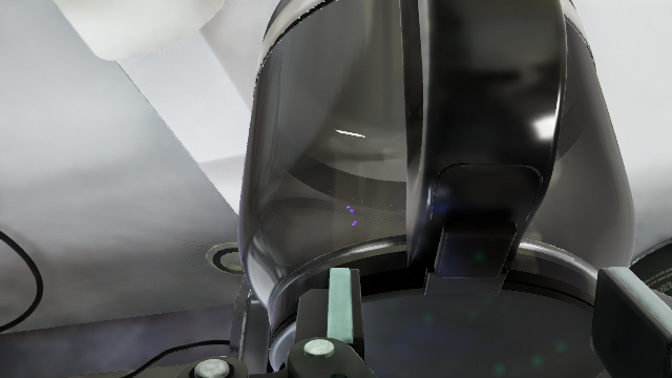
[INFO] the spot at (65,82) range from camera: 53.3 cm.
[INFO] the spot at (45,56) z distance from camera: 51.0 cm.
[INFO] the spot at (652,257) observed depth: 46.6 cm.
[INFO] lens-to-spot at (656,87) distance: 34.0 cm.
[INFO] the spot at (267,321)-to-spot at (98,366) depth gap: 48.1 cm.
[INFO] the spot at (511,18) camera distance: 13.9 cm.
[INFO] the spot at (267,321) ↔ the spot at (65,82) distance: 26.3 cm.
